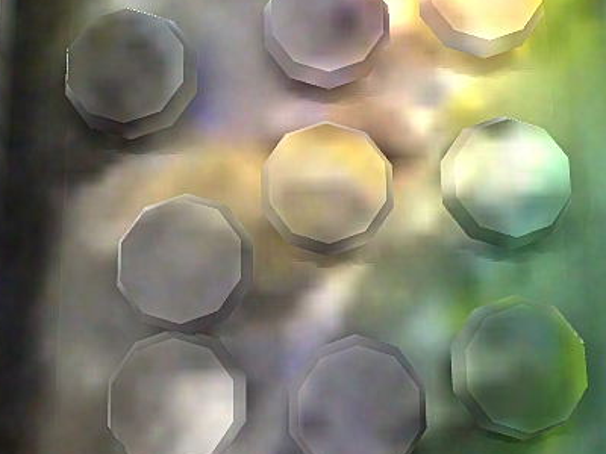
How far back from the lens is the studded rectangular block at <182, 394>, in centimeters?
6.8 cm

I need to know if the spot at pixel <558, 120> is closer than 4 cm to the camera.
No

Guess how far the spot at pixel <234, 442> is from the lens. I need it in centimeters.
7.2 cm

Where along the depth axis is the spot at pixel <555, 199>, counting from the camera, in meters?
0.069 m

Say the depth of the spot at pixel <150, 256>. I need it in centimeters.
6.9 cm

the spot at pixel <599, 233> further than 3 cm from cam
Yes

